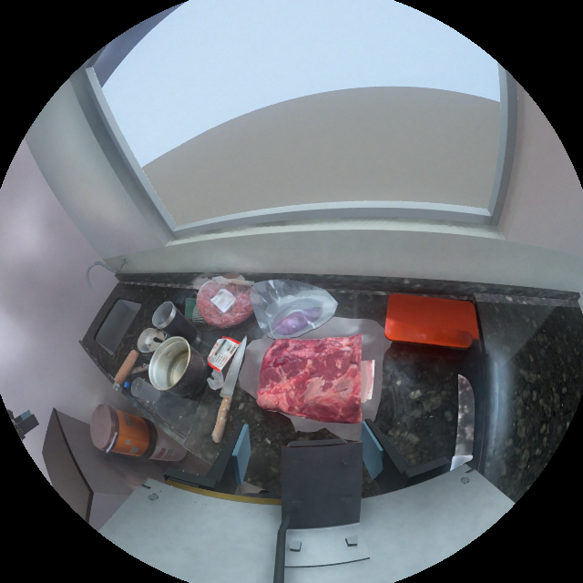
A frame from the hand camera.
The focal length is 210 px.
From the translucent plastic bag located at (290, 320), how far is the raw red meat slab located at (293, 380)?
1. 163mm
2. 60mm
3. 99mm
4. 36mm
1
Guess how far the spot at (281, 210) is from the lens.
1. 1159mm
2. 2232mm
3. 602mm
3
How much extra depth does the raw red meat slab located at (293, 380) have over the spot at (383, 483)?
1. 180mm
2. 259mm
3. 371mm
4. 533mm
3
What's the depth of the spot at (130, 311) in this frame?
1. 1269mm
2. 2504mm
1
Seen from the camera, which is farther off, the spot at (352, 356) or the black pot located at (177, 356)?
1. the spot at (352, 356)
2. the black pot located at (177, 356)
2
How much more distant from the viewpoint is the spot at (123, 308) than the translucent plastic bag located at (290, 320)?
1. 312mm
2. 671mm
2
